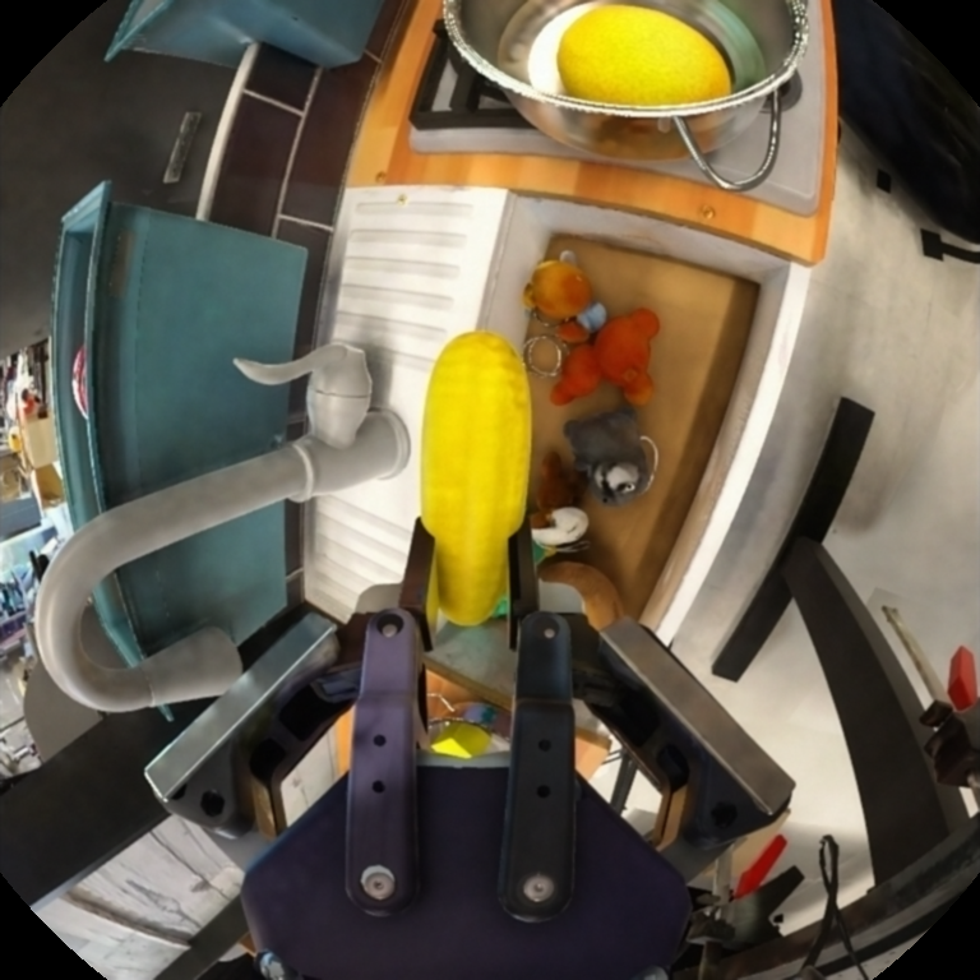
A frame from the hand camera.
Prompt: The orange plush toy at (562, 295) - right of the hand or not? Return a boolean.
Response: True

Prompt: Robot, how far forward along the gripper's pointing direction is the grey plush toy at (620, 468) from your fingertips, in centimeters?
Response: ~10.7 cm.

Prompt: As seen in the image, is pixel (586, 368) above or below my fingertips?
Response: Above.

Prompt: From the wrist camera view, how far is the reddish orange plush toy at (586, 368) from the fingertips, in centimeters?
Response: ~15.7 cm.

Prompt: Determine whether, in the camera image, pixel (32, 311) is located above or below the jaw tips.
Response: Above.

